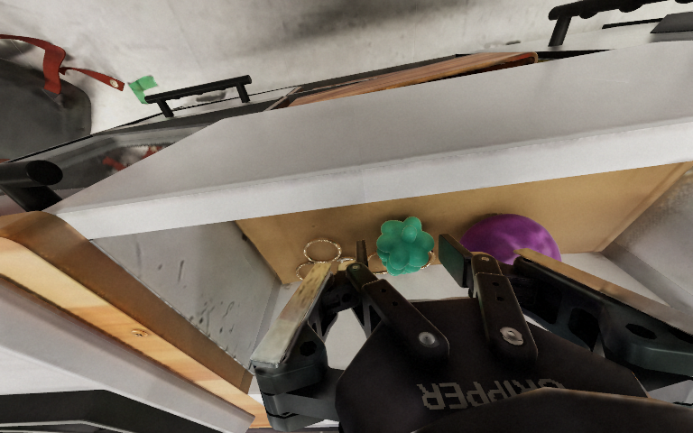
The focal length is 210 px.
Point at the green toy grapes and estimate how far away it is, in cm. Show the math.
Location: (411, 244)
Opposite edges: (377, 250), (434, 241)
Apparent size = √((434 - 377)² + (250 - 241)²) = 58 px
Physical size ≈ 4.2 cm
Depth = focal length × physical size / apparent size = 210 × 4.2 / 58 = 15.2 cm
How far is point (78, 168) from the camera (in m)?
0.250
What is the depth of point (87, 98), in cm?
54.3
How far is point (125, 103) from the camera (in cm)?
55.5
